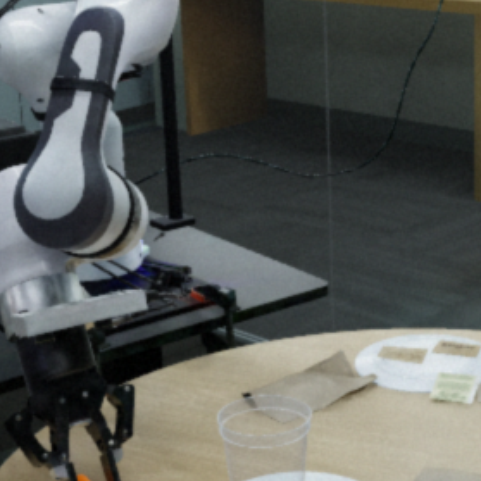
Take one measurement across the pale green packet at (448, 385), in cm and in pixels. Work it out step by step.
Real size ≈ 5.1 cm
Opposite edges: (434, 383), (475, 390)
Apparent size = √((475 - 434)² + (390 - 383)²) = 42 px
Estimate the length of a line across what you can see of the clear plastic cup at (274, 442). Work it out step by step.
Real size ≈ 7.9 cm
Opposite edges: (224, 442), (306, 442)
Apparent size = 306 - 224 = 82 px
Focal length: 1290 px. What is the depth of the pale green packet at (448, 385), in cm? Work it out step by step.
Depth = focal length · real size / apparent size = 1290 · 5.1 / 42 = 156.6 cm
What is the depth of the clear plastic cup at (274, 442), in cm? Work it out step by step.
Depth = focal length · real size / apparent size = 1290 · 7.9 / 82 = 124.3 cm
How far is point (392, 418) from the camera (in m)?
1.521
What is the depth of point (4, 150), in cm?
249.8
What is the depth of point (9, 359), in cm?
168.8
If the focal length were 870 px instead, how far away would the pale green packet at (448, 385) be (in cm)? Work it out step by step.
Depth = focal length · real size / apparent size = 870 · 5.1 / 42 = 105.6 cm
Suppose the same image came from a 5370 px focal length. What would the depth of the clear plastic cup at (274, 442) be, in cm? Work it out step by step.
Depth = focal length · real size / apparent size = 5370 · 7.9 / 82 = 517.4 cm
